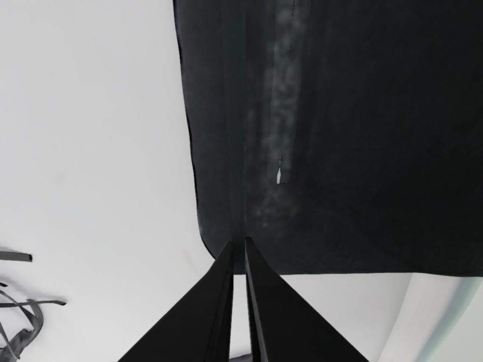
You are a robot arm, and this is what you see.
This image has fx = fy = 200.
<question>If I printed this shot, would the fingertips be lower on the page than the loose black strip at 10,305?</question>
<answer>no</answer>
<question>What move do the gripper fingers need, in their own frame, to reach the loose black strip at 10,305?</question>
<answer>left: 18.6 cm, down: 7.9 cm, forward: 2.1 cm</answer>
